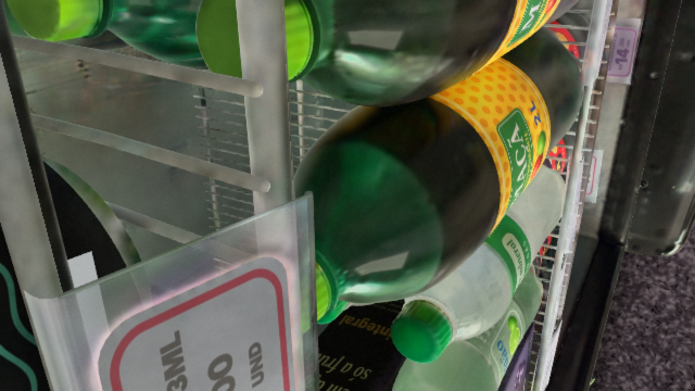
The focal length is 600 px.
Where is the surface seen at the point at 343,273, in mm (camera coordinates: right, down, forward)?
(-1, 28, 215)

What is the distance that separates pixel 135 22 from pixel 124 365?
0.582 ft

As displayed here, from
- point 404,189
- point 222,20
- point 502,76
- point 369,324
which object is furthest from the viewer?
point 369,324

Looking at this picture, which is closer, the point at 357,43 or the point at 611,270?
the point at 357,43

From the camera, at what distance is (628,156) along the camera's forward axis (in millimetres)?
789

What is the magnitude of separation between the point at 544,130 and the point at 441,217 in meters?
0.122

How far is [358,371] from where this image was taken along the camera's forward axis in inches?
18.97

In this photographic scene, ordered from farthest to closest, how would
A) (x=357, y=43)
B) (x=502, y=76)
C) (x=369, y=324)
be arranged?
1. (x=369, y=324)
2. (x=502, y=76)
3. (x=357, y=43)

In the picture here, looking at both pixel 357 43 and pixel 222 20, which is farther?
pixel 357 43

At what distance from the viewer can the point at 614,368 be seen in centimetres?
134.4

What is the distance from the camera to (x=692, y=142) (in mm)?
788

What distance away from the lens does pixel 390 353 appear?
1.644 ft

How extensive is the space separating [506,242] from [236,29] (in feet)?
0.810

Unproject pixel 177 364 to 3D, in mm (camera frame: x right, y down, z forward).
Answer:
(-25, 24, 86)

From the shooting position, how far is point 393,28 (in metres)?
0.188

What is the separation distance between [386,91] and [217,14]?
2.76 inches

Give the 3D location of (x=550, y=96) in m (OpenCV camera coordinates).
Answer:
(0.115, -0.056, 0.340)

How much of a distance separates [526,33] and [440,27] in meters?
0.099

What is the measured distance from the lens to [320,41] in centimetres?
17.2

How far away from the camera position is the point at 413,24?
0.627 ft

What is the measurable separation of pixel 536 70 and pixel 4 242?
1.016 feet

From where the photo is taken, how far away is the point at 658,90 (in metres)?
0.744

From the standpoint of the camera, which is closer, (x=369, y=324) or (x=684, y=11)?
(x=369, y=324)
